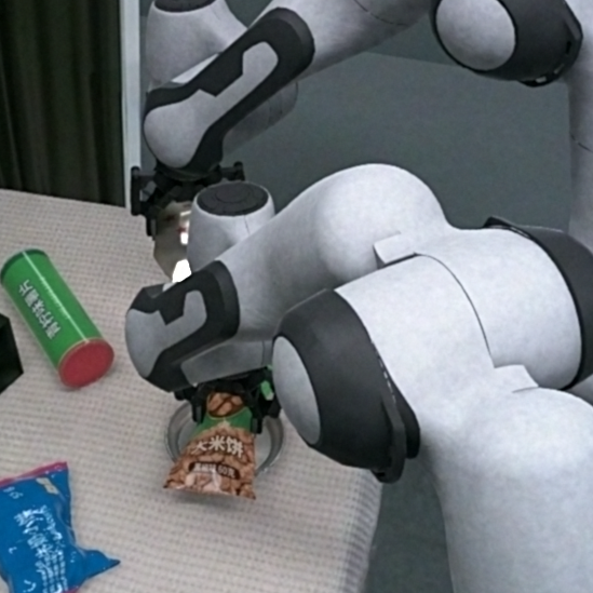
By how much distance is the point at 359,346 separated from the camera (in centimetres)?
65.9

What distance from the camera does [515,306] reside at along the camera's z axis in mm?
683

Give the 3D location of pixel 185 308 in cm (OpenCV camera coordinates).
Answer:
(-9.0, 1.0, 93.6)

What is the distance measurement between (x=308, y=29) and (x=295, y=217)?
0.300 metres

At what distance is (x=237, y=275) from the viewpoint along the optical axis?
0.876 meters

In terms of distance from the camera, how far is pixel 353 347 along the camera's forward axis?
659mm

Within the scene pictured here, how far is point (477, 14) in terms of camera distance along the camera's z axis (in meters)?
0.866

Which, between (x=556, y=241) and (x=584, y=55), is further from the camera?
(x=584, y=55)

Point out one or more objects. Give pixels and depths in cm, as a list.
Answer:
- blue snack bag [18,533]: 121.4 cm
- green chip can [46,309]: 140.8 cm

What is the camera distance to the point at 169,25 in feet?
3.973

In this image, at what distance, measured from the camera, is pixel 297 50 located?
1035mm

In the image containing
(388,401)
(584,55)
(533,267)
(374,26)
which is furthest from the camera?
(374,26)

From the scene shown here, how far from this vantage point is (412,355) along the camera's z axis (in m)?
0.661

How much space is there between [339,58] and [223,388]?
40.5 cm

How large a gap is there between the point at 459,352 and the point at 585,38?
0.342 metres

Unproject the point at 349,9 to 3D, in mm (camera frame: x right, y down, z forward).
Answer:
(45, -248, 1011)

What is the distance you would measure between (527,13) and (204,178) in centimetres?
60.6

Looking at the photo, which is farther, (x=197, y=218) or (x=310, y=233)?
(x=197, y=218)
